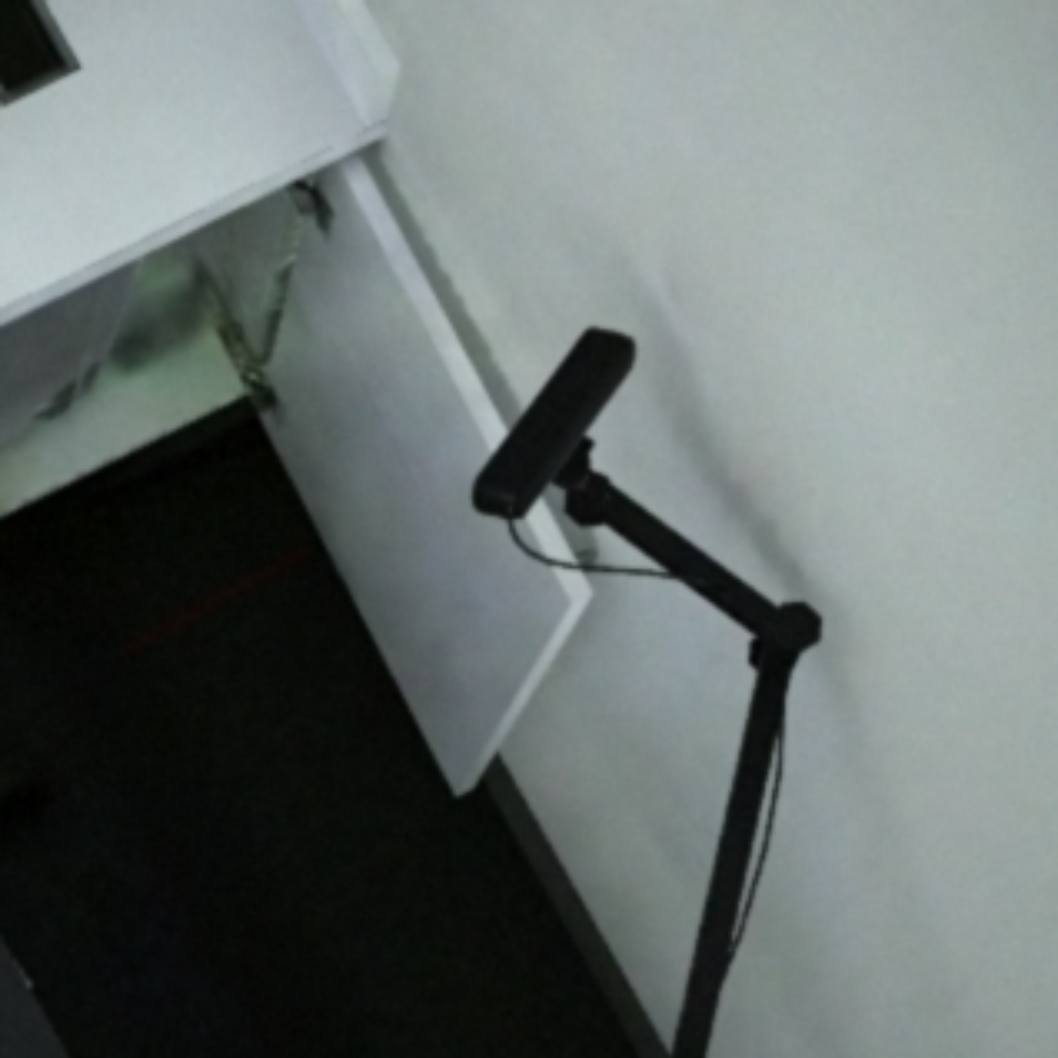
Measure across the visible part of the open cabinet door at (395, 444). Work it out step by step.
Actual span ≈ 42.8 cm
Edge pixels: (296, 253), (528, 701)
Apparent span = sqrt((528 - 296)^2 + (701 - 253)^2) = 505 px
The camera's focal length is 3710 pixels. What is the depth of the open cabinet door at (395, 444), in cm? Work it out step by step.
Distance from the camera = focal length * actual span / apparent span = 3710 * 42.8 / 505 = 314.4 cm
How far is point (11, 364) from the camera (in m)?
3.23
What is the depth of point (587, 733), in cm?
316.4
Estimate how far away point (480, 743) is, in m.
3.30
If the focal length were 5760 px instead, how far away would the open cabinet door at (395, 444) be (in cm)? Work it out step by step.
Distance from the camera = focal length * actual span / apparent span = 5760 * 42.8 / 505 = 488.2 cm
